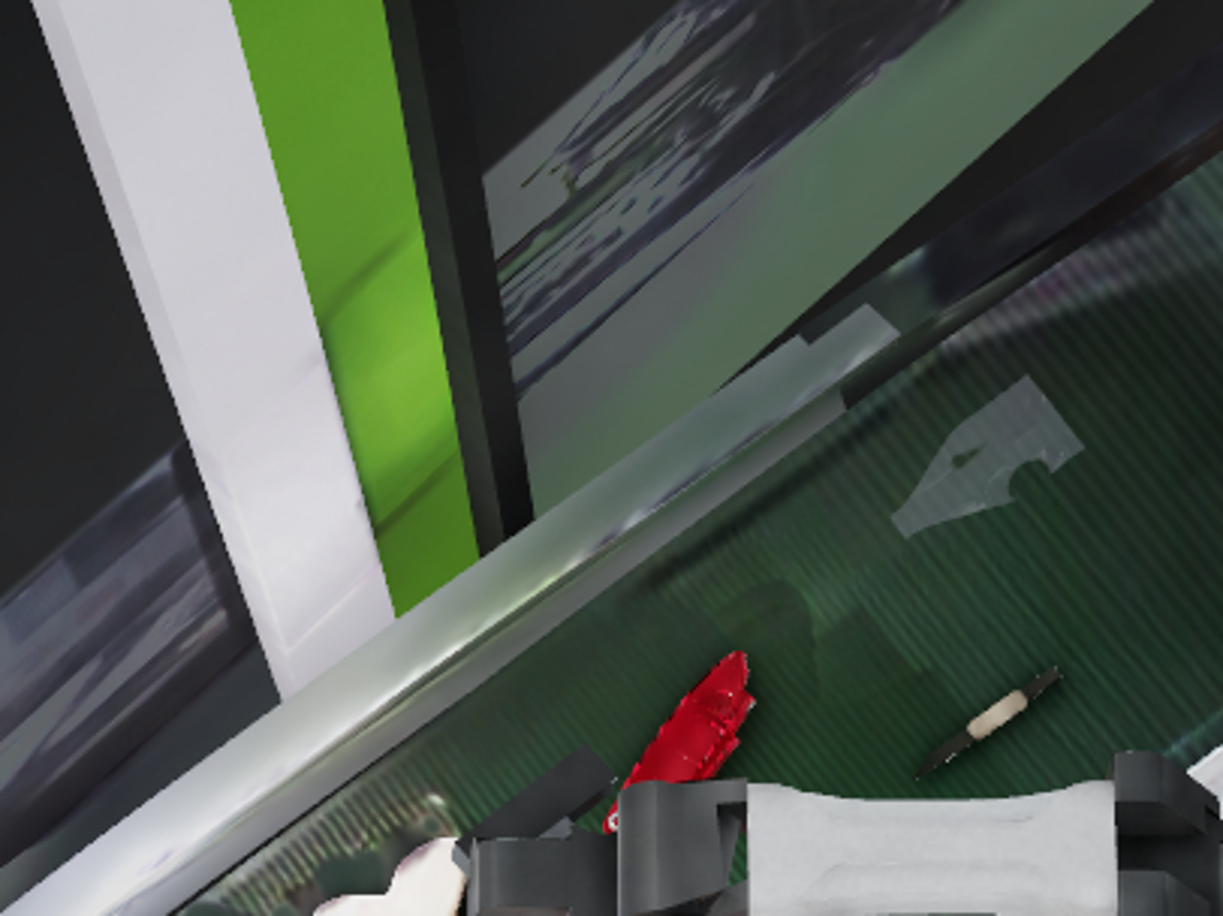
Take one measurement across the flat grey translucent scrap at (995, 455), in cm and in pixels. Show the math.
Physical span ≈ 11.6 cm
Edges: (897, 528), (1056, 411)
Span in pixels = √((1056 − 897)² + (528 − 411)²) = 197 px
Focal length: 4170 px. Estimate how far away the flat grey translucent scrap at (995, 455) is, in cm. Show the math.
Distance from the camera = focal length × physical span / span in pixels = 4170 × 11.6 / 197 = 245.5 cm
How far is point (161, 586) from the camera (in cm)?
230.2
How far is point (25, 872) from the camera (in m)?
2.47
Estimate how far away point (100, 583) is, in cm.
223.4
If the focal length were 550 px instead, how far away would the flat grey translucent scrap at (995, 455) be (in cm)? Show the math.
Distance from the camera = focal length × physical span / span in pixels = 550 × 11.6 / 197 = 32.4 cm
